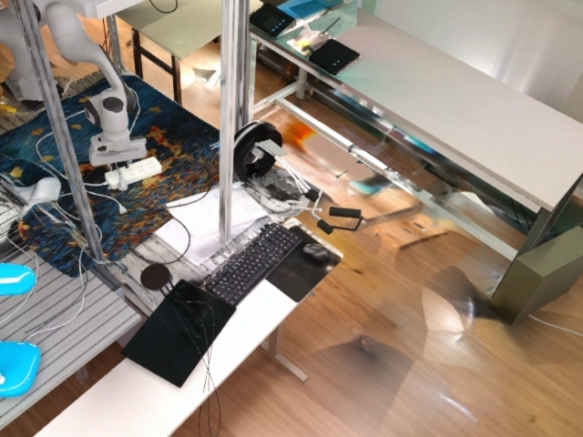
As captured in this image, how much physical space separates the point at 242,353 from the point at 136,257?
51.9 centimetres

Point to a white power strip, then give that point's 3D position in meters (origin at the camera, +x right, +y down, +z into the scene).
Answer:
(135, 168), at (-0.604, -0.192, 2.298)

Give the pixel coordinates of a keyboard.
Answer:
(234, 279)

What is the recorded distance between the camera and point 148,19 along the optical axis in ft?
10.62

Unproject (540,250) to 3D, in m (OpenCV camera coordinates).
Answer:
(1.126, 0.146, 2.688)

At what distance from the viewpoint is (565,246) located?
8.921 ft

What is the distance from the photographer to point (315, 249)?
211.4cm

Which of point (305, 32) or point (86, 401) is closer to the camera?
point (86, 401)

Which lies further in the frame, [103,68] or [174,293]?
[103,68]

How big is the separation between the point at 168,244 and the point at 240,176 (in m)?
0.37

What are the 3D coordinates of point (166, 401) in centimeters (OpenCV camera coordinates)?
(-36.5, 53.5, 173.5)

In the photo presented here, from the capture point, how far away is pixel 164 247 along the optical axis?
6.879 ft

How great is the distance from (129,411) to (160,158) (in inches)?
41.30

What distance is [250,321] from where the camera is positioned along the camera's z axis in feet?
6.36

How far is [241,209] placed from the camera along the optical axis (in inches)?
87.70

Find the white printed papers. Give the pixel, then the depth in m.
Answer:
(206, 218), 2.185 m

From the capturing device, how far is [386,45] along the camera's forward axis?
310.1 cm

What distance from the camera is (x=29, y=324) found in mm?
1768

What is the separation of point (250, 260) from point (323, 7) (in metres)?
1.82

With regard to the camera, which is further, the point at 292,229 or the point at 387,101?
the point at 387,101
